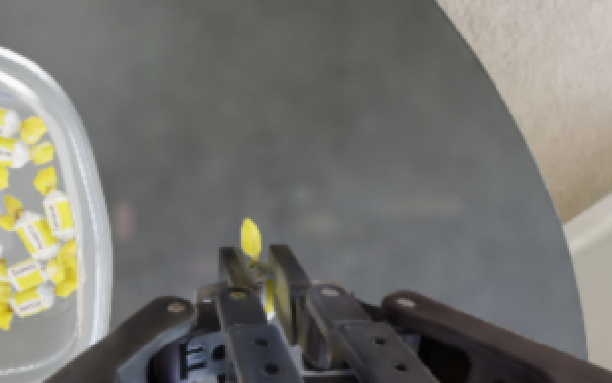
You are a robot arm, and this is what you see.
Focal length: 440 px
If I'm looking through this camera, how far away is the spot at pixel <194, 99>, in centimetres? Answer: 22 cm.
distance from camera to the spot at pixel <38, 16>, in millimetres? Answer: 192 mm.
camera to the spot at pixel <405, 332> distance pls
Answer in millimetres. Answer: 126 mm.
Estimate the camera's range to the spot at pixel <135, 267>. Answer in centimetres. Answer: 23 cm.
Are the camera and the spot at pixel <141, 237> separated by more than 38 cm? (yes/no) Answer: No.
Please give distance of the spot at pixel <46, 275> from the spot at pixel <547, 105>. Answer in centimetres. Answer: 115 cm.
